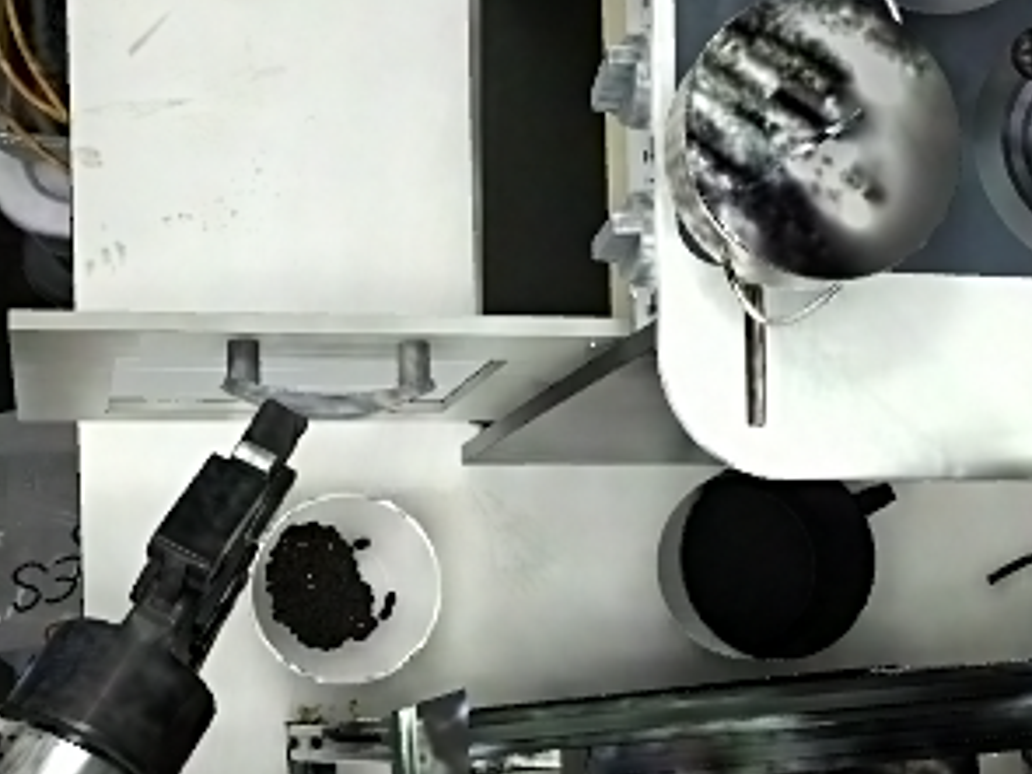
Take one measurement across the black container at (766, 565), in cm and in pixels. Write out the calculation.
True span ~ 13.6 cm
Edge pixels: (658, 553), (874, 578)
Span in the image = sqrt((874 - 658)**2 + (578 - 553)**2) = 217 px
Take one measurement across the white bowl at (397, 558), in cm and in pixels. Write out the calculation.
True span ~ 11.6 cm
Edge pixels: (344, 493), (344, 686)
Span in the image = 686 - 493 = 193 px
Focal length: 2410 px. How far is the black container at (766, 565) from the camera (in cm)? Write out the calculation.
Depth = focal length * true span / span in the image = 2410 * 13.6 / 217 = 151.0 cm
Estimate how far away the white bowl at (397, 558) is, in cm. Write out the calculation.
Depth = focal length * true span / span in the image = 2410 * 11.6 / 193 = 144.8 cm
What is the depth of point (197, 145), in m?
1.49
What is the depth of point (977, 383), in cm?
106.1
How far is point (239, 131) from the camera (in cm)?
150.2
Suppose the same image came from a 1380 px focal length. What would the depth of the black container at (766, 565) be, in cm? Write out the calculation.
Depth = focal length * true span / span in the image = 1380 * 13.6 / 217 = 86.5 cm
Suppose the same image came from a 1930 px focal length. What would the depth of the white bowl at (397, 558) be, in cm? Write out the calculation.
Depth = focal length * true span / span in the image = 1930 * 11.6 / 193 = 116.0 cm
